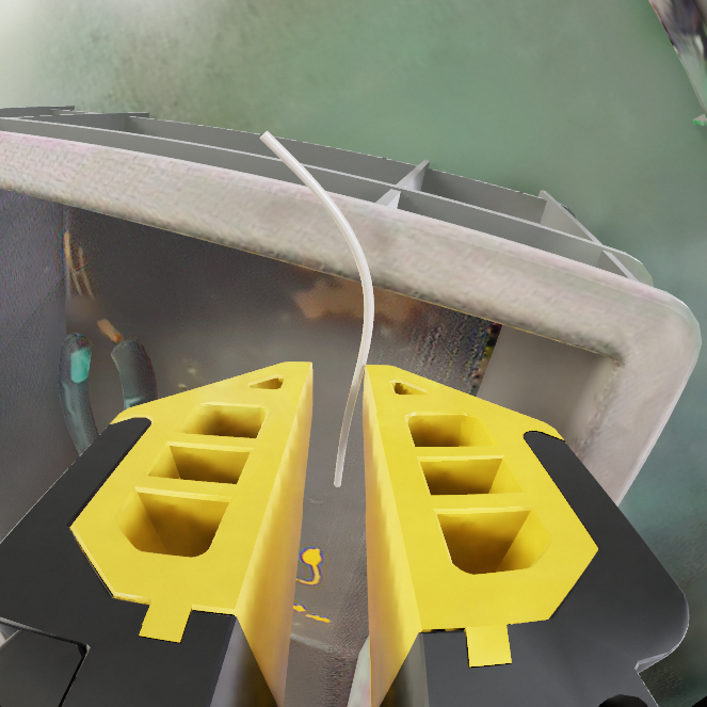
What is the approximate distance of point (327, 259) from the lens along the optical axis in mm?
84

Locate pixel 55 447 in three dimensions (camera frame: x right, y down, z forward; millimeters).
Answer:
(-177, 59, 271)

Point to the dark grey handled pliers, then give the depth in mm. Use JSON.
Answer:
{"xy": [71, 372], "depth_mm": 245}

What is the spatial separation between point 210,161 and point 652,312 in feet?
0.316

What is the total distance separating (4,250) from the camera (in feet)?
0.632

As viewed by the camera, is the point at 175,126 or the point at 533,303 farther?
the point at 175,126

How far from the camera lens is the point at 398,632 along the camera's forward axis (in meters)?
0.050

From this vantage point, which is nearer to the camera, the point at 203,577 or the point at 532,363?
the point at 203,577

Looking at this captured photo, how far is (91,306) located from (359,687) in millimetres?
264

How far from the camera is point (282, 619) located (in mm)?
70

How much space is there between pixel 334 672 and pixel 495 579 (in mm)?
334

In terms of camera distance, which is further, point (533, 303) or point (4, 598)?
point (533, 303)

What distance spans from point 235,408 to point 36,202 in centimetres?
19.9

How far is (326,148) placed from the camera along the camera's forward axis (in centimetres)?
17.3

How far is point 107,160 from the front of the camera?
0.086 m

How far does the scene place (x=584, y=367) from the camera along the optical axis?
3.81 inches

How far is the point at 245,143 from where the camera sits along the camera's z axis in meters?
0.178

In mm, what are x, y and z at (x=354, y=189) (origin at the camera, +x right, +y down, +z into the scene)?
(0, -34, 105)
